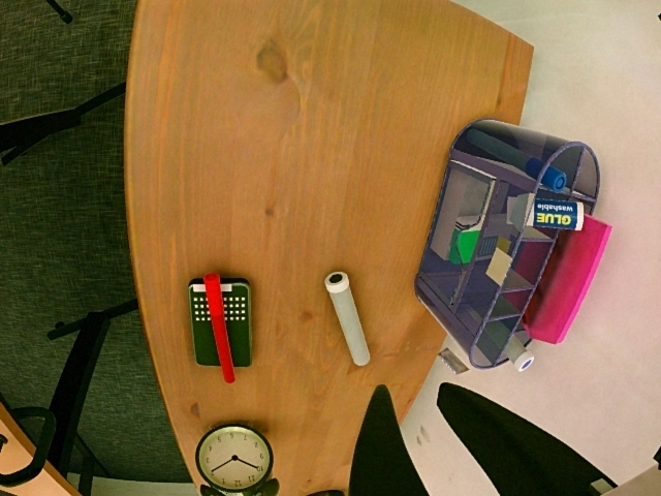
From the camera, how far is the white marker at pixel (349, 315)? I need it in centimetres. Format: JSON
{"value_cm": 30.2}
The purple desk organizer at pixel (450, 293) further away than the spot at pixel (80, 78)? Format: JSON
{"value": false}
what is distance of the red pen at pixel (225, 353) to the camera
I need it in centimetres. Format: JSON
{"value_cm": 28.0}
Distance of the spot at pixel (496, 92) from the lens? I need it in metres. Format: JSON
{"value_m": 0.258}
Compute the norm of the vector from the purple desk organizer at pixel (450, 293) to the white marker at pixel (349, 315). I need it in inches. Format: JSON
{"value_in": 3.8}
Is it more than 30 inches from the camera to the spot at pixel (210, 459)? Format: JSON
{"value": false}
